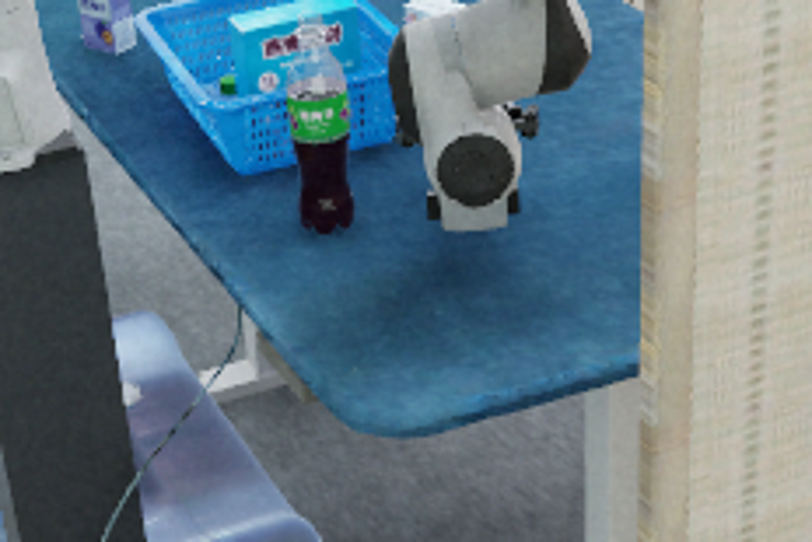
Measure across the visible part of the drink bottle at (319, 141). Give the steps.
Real size ≈ 23.9 cm
Endpoints: (311, 10), (326, 234)
Size in the image = sqrt((326 - 311)^2 + (234 - 10)^2) = 225 px
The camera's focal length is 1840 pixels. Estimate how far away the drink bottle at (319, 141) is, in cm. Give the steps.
Depth = focal length * real size / size in the image = 1840 * 23.9 / 225 = 195.4 cm
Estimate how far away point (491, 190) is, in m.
1.65
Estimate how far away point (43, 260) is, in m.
1.87
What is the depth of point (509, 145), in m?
1.64
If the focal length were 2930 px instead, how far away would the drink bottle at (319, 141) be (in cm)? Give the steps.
Depth = focal length * real size / size in the image = 2930 * 23.9 / 225 = 311.2 cm
